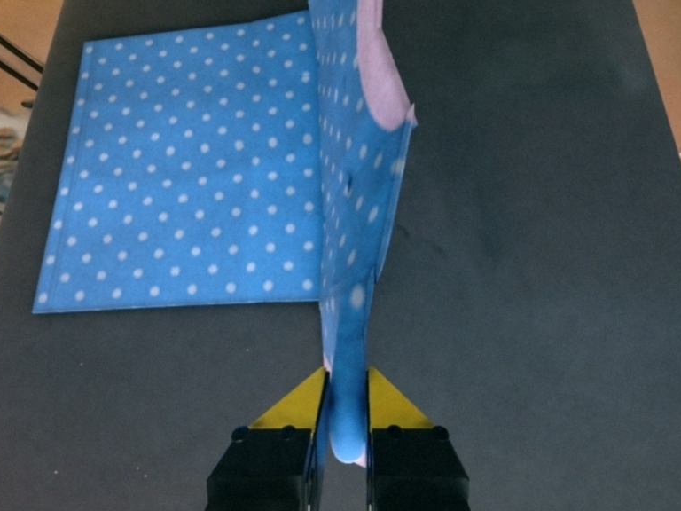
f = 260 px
Q1. What depth does the camera see pixel [633, 351] at? Use cm. Answer in JSON.
A1. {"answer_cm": 20.2}

Q2. Compute the norm of the vector from pixel [634, 283] to pixel [443, 32]. Use cm. Answer in JSON.
A2. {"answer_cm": 31.7}

Q3. Let me know the depth of pixel [50, 478]. Use cm. Answer in JSON.
A3. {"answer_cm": 23.8}

Q4. From this vantage point, how far off is pixel [638, 35]? Use cm. Answer in JSON.
A4. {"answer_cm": 26.3}

Q5. Is pixel [447, 326] farther from the camera than pixel [252, 175], or is it the other way around? Answer in JSON.
A5. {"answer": "pixel [252, 175]"}

Q6. From the viewpoint of this shot, is pixel [443, 32] under 62 cm away? Answer in JSON.
A6. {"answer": true}

